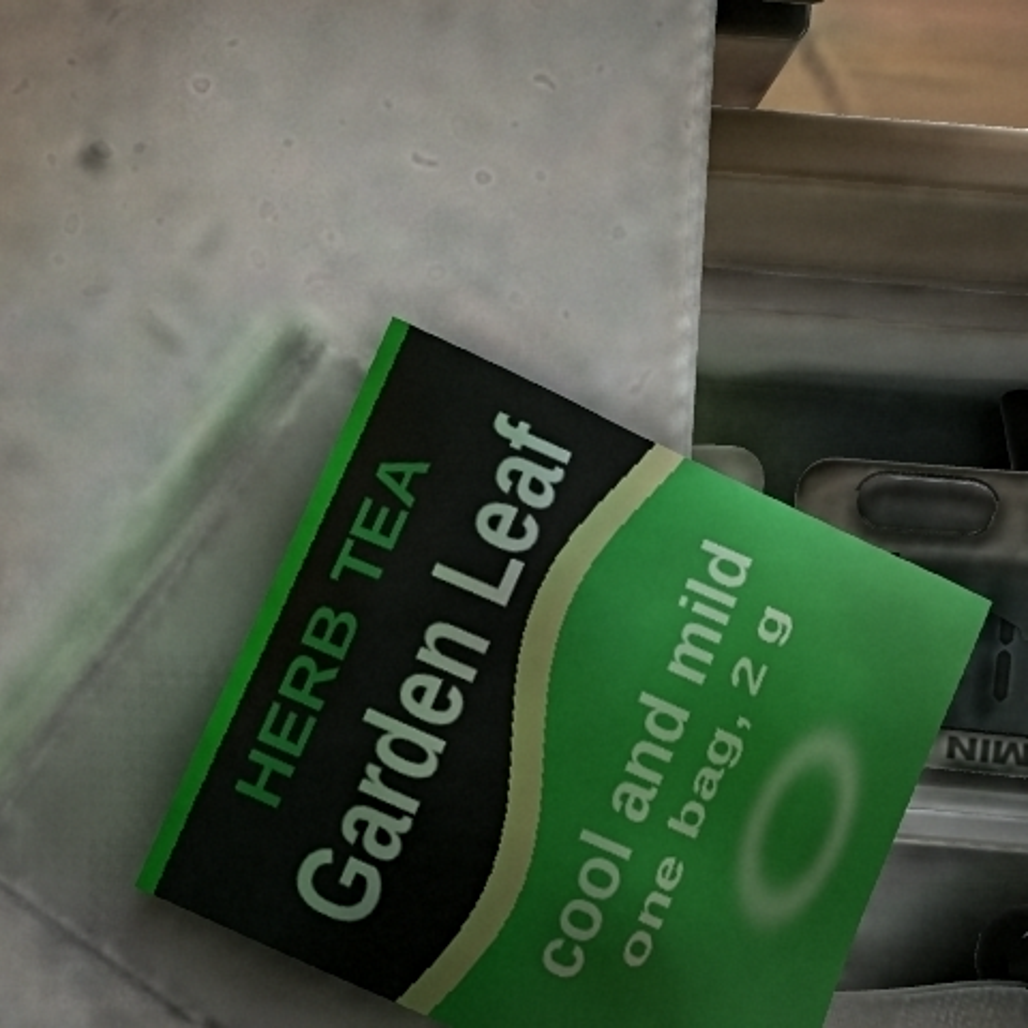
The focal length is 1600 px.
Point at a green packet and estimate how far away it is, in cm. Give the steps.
Pixel: (485, 639)
Edges: (264, 601), (877, 880)
Apparent span = √((877 − 264)² + (880 − 601)²) = 674 px
Actual span ≈ 7.1 cm
Distance = focal length × actual span ÷ apparent span = 1600 × 7.1 ÷ 674 = 16.9 cm
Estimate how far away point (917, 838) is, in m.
0.282
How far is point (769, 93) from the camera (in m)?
1.120
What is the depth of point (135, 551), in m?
0.175
